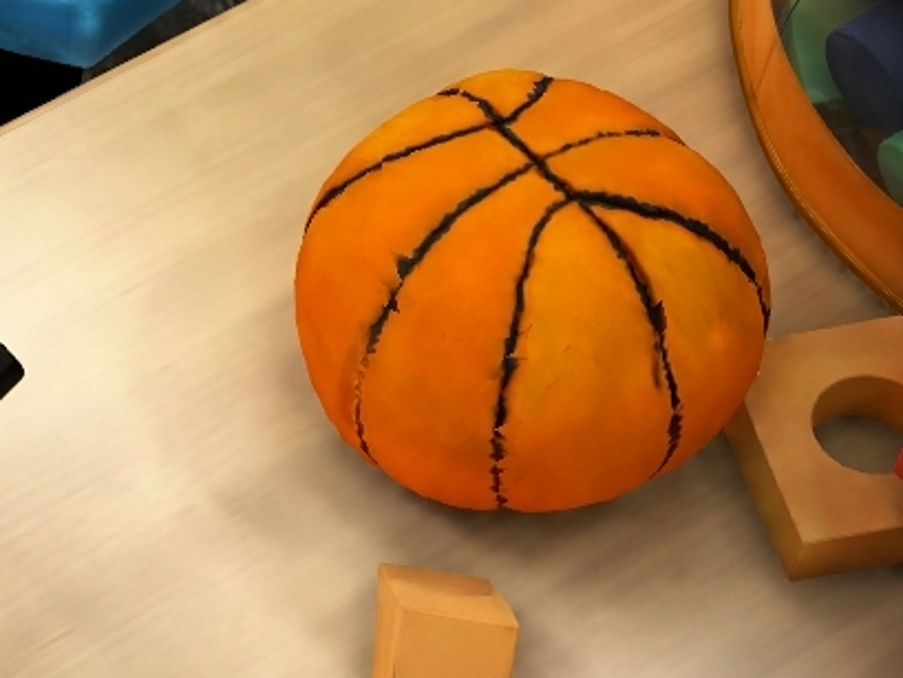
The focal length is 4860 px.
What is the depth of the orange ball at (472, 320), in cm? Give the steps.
True size ≈ 13.8 cm
Endpoints: (320, 397), (734, 190)
Size in the image = √((734 - 320)² + (397 - 190)²) = 463 px
Depth = focal length × true size / size in the image = 4860 × 13.8 / 463 = 144.9 cm
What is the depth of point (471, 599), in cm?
142.3
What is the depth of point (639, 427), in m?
1.422
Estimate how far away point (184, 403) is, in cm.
149.9
